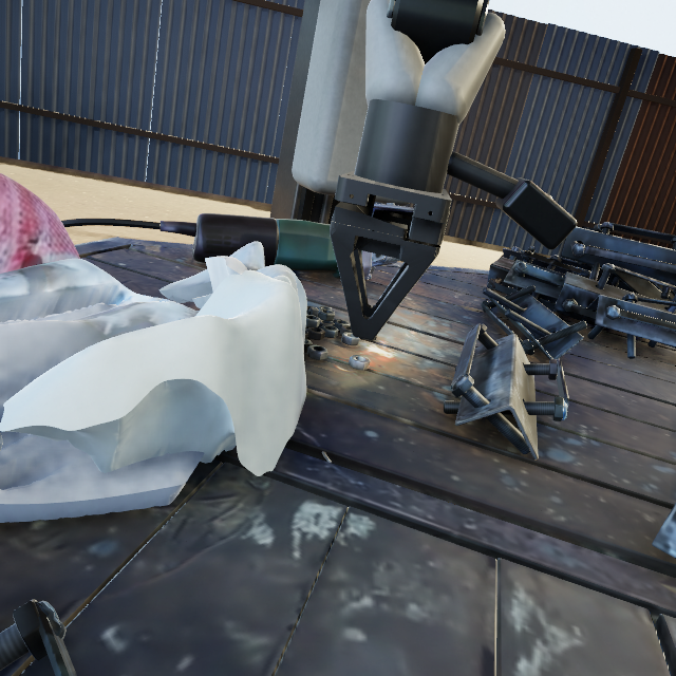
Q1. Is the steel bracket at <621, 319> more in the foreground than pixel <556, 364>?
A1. nope

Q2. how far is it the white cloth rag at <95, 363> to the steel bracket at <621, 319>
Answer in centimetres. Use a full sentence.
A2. The direct distance between the white cloth rag at <95, 363> and the steel bracket at <621, 319> works out to 51.7 centimeters.

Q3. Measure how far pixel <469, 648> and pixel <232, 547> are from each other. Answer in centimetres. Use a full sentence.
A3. distance from pixel <469, 648> to pixel <232, 547> is roughly 9.2 centimeters

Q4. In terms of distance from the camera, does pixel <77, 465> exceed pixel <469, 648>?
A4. yep

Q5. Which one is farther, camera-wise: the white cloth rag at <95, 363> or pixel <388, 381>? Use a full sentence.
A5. Ranking the white cloth rag at <95, 363> and pixel <388, 381> by depth, the farther comes out as pixel <388, 381>.

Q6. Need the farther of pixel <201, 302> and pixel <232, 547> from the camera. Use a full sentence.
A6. Between pixel <201, 302> and pixel <232, 547>, the one lying at greater depth is pixel <201, 302>.

